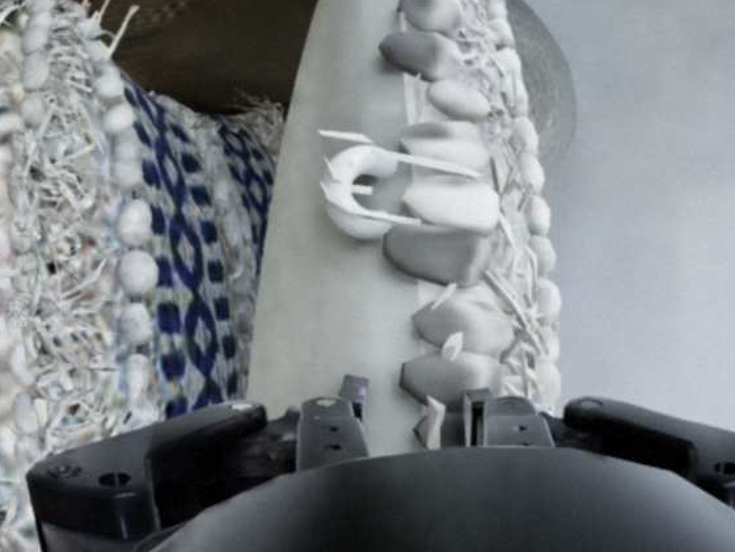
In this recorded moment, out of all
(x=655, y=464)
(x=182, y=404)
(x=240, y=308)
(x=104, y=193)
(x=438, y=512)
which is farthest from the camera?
(x=240, y=308)

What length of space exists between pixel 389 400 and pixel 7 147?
15.4 centimetres

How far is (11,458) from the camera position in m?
0.166

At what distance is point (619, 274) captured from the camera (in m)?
1.077

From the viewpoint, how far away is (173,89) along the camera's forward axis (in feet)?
1.711

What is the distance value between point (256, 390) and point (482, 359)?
0.111 meters

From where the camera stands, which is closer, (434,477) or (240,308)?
(434,477)

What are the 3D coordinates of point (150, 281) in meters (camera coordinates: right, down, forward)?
(-0.084, 0.003, 0.206)

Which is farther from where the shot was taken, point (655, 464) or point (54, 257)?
point (54, 257)

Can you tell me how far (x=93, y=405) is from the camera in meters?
0.187

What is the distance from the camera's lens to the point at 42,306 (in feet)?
0.566

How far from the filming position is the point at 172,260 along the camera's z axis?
0.255 meters

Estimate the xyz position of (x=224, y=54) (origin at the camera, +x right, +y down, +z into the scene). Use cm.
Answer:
(-11.3, -17.0, 40.2)

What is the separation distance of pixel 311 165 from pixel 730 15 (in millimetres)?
1196

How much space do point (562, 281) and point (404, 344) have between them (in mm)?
1017

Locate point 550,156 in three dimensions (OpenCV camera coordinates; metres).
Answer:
(0.262, -0.168, 0.755)

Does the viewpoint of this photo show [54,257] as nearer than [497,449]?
No

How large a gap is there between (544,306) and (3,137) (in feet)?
0.664

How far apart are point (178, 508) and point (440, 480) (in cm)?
8.8

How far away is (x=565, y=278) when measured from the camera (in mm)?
1096

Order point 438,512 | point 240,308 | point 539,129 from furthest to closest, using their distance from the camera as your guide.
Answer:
point 539,129, point 240,308, point 438,512

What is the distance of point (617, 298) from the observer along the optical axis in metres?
1.086

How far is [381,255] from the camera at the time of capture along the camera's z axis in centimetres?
16.7
